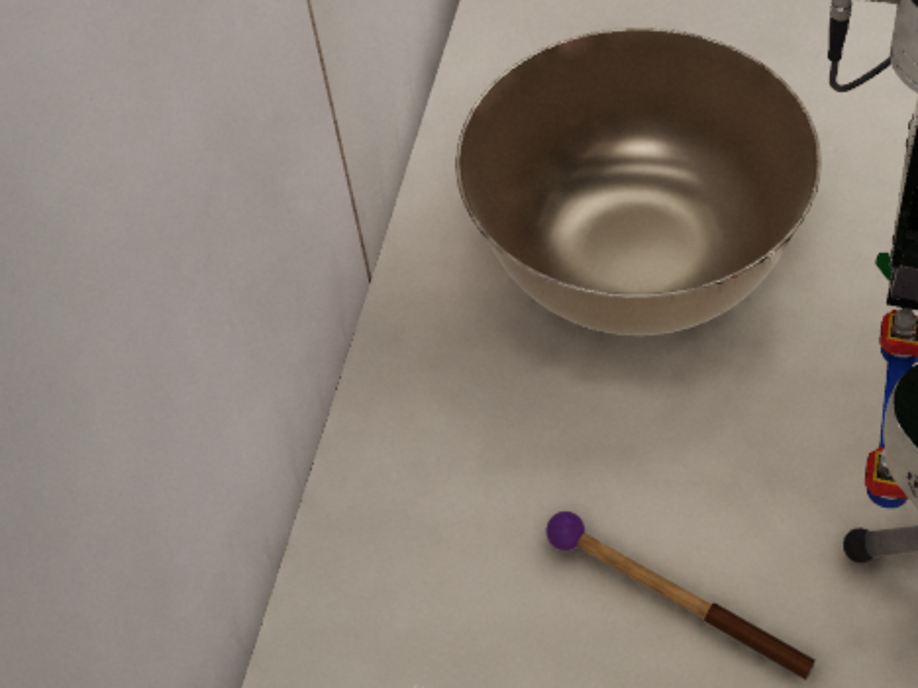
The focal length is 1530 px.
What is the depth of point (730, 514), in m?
0.86
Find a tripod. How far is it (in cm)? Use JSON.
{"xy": [864, 547], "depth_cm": 82.8}
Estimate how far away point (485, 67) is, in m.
1.12
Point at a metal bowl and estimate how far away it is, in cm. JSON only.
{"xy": [658, 236], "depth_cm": 100.4}
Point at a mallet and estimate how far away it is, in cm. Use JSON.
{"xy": [783, 653], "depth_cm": 79.6}
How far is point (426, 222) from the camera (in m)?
1.02
